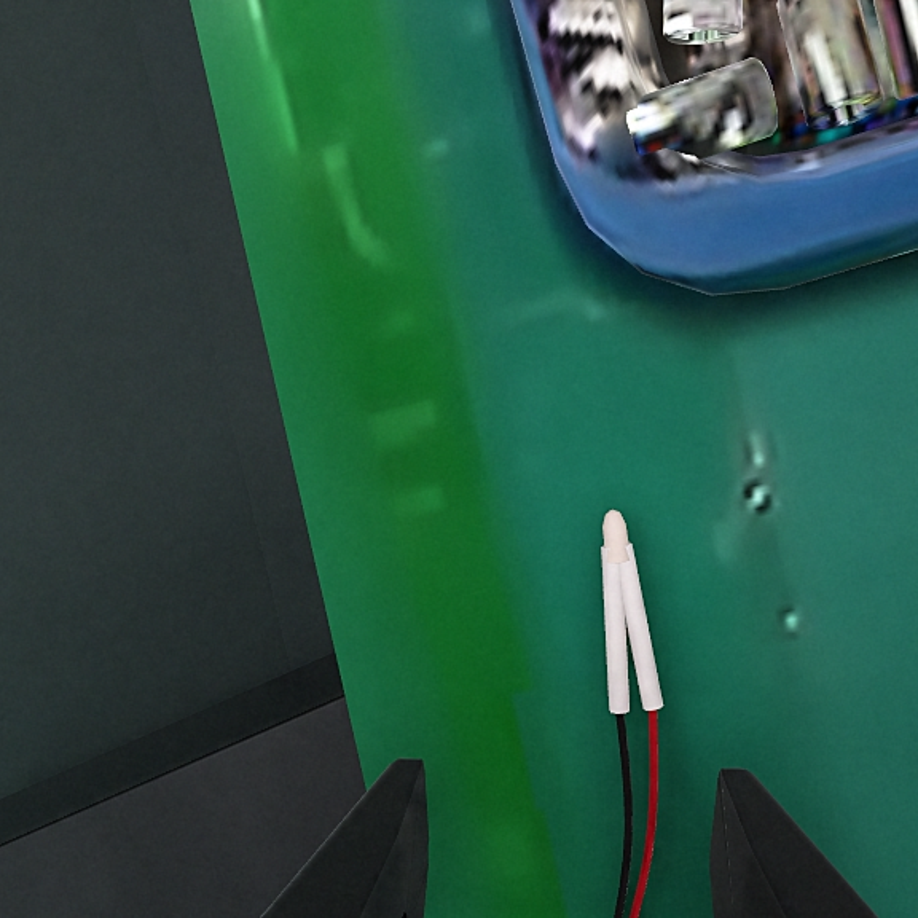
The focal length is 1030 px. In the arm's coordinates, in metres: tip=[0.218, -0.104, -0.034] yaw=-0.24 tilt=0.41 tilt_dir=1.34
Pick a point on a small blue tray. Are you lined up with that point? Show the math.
Small blue tray: pixel (727, 239)
Spot straight below the gripper: (567, 710)
Error right in the image ≈ 0.017 m
Error up in the image ≈ 0.062 m
Image right, in the arm's axes = (cos(yaw), sin(yaw)) = (cos(-0.24), sin(-0.24)) = (0.971, -0.238)
Image up, in the arm's axes = (-sin(yaw), cos(yaw)) = (0.238, 0.971)
Move = error right × image right + error up × image up = 0.017 × (0.971, -0.238) + 0.062 × (0.238, 0.971) = (0.031, 0.056) m
Target = tip + move = (0.218, -0.104) + (0.031, 0.056) = (0.249, -0.048) m
Length of the move = √(0.031² + 0.056²) = 0.064 m
Lined up (within 0.02 m)? 0.064 ≥ 0.02, so no
